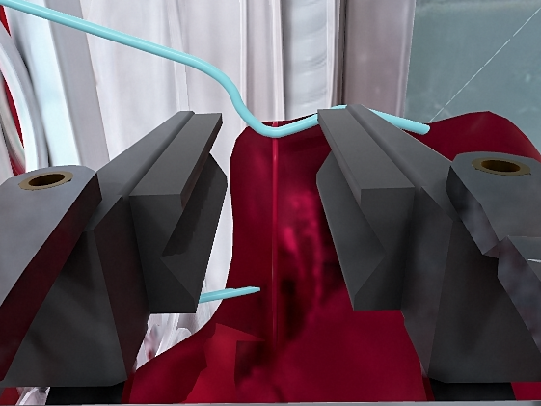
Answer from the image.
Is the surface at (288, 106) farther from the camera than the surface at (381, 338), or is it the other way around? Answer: The surface at (288, 106) is further.
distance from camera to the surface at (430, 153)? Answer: 65 mm or so.
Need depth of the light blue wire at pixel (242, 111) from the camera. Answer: Looks like 113 mm.
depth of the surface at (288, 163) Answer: About 127 mm from the camera.
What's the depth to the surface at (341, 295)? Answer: It's about 117 mm away.
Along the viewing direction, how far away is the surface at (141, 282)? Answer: Roughly 61 mm.
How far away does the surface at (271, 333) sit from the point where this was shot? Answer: I'd estimate 132 mm.
